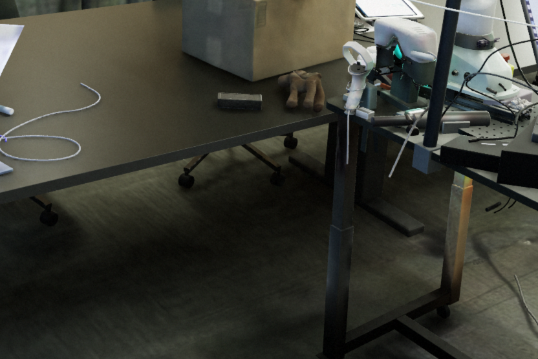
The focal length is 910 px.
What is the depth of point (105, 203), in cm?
353.4
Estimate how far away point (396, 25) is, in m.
2.276
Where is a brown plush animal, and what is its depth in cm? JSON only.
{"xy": [308, 83], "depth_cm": 263.8}
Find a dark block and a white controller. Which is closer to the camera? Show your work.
Dark block: at (235, 102), depth ≈ 260.7 cm
White controller: at (365, 63), depth ≈ 227.2 cm
Compare the depths: 227.2 < 260.7
Answer: white controller
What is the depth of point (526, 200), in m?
1.947
